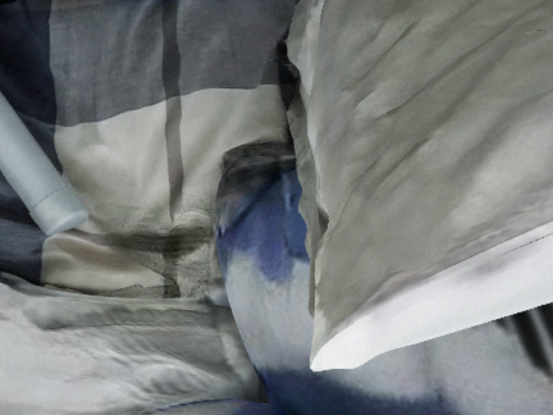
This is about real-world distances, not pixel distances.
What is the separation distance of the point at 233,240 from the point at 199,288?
0.125 feet

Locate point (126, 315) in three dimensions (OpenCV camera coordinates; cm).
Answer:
(-8.3, 5.9, 78.3)

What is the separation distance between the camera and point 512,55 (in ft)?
1.822

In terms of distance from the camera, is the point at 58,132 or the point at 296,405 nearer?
the point at 296,405

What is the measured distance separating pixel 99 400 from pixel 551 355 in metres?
0.240

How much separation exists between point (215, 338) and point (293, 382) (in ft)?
0.195

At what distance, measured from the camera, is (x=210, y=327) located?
0.794 m

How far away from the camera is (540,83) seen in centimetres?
53.4

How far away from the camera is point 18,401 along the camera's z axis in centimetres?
75.6

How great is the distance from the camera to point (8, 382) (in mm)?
756

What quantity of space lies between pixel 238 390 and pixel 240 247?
0.079 m

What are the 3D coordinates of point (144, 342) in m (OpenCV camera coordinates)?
(-0.072, 0.073, 0.773)

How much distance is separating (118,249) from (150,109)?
85 millimetres

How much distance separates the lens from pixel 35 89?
0.861 metres

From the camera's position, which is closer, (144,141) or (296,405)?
(296,405)

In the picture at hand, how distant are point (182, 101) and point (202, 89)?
0.047 feet

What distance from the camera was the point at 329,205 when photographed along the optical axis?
0.603 metres

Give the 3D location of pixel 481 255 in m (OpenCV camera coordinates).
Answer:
(0.071, 0.017, 0.488)

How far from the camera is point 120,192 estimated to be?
0.842 metres

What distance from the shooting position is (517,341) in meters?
0.740
